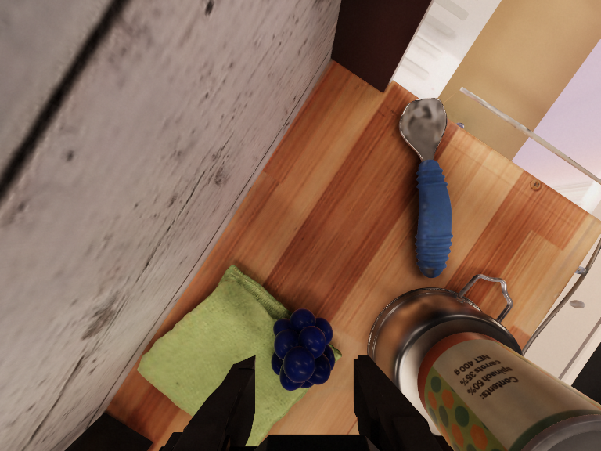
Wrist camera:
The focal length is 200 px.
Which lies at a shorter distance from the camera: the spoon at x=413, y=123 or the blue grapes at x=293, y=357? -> blue grapes
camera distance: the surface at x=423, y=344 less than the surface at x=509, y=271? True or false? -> True.
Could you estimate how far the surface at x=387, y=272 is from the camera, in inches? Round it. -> 6
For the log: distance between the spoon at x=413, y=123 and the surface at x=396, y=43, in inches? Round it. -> 2
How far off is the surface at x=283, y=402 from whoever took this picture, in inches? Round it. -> 6
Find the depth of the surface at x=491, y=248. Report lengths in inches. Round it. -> 6
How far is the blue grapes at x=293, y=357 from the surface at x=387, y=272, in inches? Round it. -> 4
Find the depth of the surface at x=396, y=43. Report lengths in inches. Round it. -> 5
